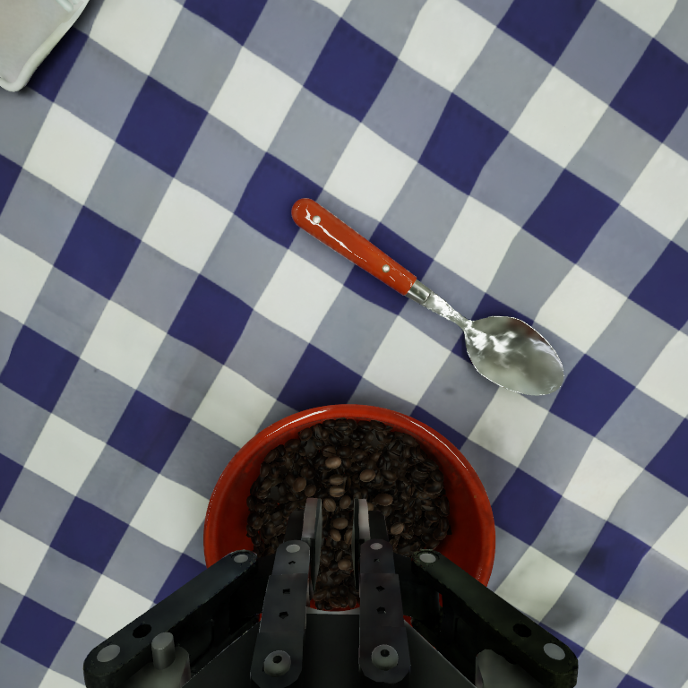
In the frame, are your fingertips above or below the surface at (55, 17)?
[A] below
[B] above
A

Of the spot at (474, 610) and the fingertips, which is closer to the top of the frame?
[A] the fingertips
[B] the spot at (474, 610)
A

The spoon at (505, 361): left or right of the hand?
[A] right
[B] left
A

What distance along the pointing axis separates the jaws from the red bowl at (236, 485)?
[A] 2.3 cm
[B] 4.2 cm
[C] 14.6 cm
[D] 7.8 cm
B

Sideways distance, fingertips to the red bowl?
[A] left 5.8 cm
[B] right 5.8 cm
A

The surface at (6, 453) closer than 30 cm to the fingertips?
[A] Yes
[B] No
A

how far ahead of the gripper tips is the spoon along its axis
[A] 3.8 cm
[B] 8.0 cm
B

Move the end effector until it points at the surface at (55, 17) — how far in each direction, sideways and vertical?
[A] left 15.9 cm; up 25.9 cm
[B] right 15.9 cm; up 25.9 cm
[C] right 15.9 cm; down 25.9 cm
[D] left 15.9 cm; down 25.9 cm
A

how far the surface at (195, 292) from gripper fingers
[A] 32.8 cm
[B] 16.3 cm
B

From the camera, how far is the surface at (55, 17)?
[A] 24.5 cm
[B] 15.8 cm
A

